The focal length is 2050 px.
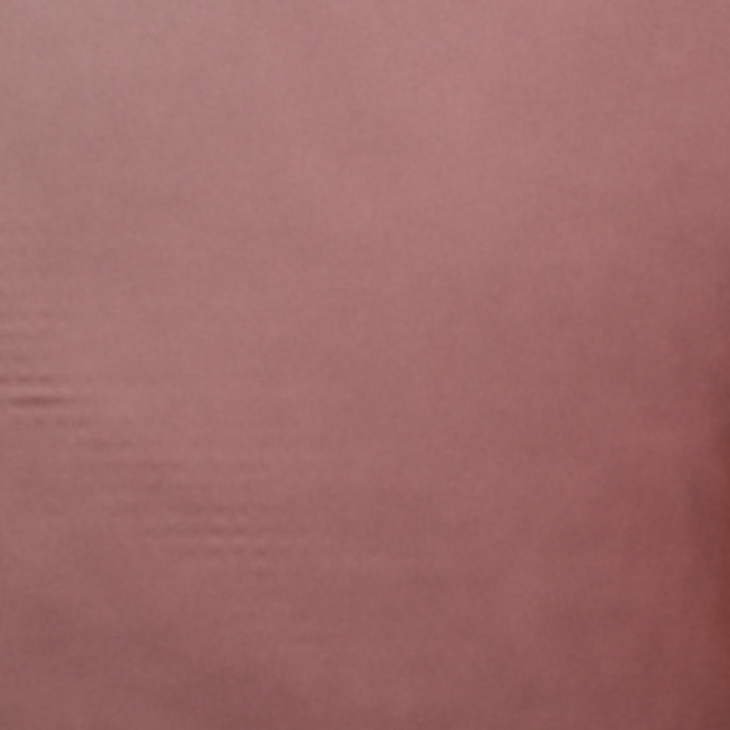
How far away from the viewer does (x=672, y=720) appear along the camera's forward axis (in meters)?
0.10

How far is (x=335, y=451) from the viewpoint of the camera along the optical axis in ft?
0.29

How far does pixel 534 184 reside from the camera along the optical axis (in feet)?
0.27

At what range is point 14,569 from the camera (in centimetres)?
9.4

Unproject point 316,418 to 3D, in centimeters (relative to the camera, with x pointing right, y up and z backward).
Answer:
(-0.2, -0.2, -8.7)

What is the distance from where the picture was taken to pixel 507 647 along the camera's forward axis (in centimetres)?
9.3

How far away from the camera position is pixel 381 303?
84 millimetres

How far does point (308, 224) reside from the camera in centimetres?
8.2

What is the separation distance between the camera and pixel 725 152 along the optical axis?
8.2cm

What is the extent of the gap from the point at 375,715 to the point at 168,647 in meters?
0.01

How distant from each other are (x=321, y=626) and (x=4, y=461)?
16 mm

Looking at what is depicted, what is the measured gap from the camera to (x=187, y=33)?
0.257ft

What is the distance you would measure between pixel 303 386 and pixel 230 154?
11 mm

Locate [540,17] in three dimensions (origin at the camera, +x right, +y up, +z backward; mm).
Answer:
(7, 13, -78)

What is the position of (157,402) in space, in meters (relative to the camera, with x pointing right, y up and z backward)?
(-0.009, -0.002, -0.087)
